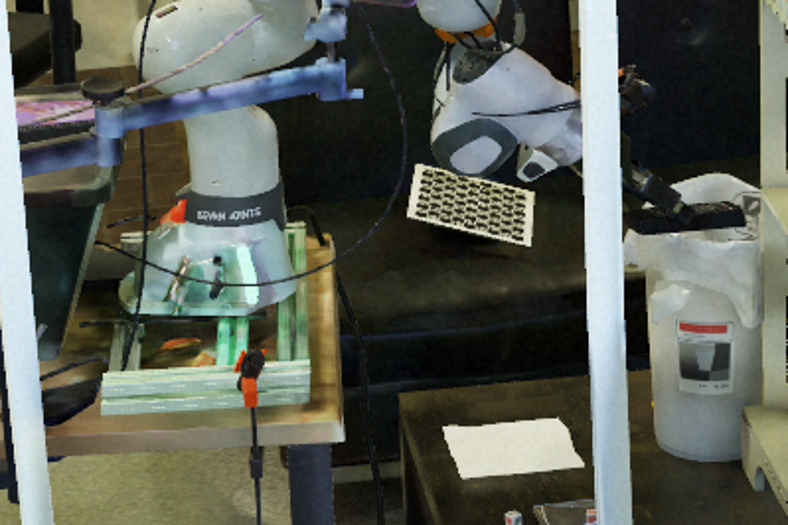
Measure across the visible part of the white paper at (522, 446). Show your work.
Actual size ~ 16.9 cm
Edges: (450, 452), (572, 443)
Size in pixels = sqrt((572 - 450)**2 + (452 - 443)**2) = 122 px
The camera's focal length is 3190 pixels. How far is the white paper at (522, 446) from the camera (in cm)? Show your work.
Distance from the camera = focal length * actual size / size in pixels = 3190 * 16.9 / 122 = 441.9 cm
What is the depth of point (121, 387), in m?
3.78
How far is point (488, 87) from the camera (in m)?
3.81
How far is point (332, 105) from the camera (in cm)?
535.9
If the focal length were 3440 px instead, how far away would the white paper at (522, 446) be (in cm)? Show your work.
Distance from the camera = focal length * actual size / size in pixels = 3440 * 16.9 / 122 = 476.5 cm
